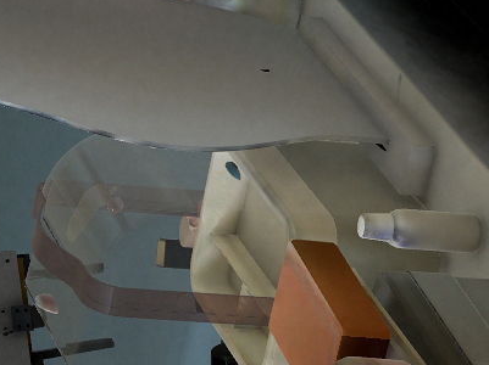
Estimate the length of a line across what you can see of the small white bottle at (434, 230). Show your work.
True span ≈ 3.4 cm
Edge pixels: (433, 250), (436, 211)
Span in pixels = sqrt((436 - 433)^2 + (250 - 211)^2) = 39 px
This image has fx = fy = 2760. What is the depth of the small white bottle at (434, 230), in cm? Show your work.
Distance from the camera = focal length * true span / span in pixels = 2760 * 3.4 / 39 = 240.6 cm
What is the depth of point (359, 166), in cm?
263.7
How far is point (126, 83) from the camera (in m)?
2.60
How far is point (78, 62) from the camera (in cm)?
263.2
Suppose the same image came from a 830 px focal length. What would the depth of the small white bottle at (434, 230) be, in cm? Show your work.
Distance from the camera = focal length * true span / span in pixels = 830 * 3.4 / 39 = 72.4 cm
